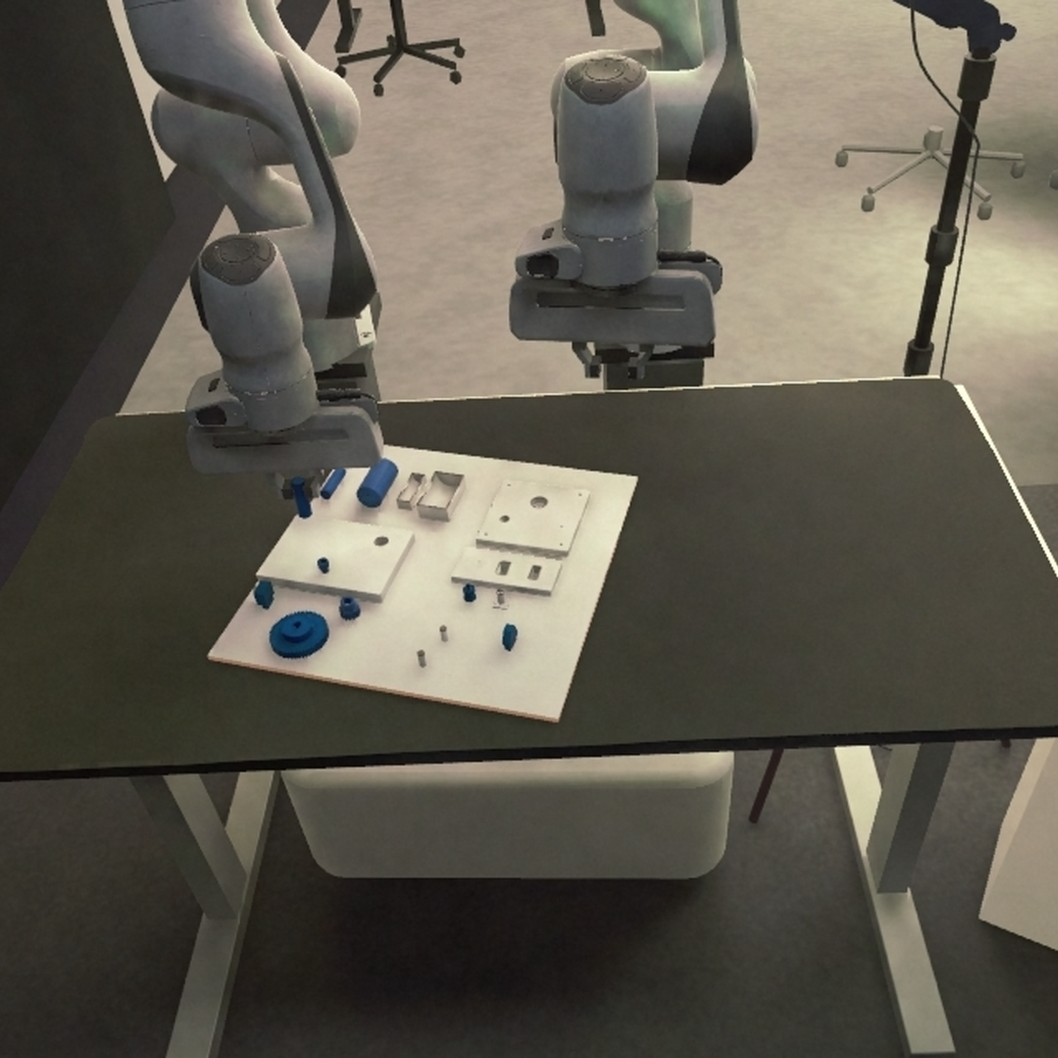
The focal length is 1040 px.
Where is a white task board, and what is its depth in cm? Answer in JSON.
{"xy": [405, 630], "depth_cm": 111.9}
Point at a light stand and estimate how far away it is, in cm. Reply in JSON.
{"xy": [972, 10], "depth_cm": 115.0}
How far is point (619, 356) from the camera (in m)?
1.495
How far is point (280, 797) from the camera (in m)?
1.976
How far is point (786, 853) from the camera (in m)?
1.837
